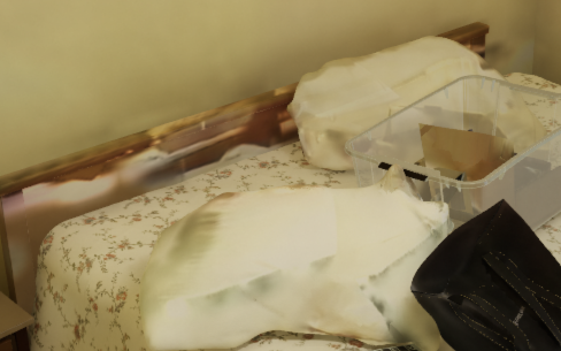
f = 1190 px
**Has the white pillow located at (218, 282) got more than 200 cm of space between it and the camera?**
yes

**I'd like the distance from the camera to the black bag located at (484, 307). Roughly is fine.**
~231 cm

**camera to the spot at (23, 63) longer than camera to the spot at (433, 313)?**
yes

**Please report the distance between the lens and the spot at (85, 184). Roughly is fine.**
~308 cm

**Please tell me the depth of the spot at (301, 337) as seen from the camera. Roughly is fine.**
~257 cm

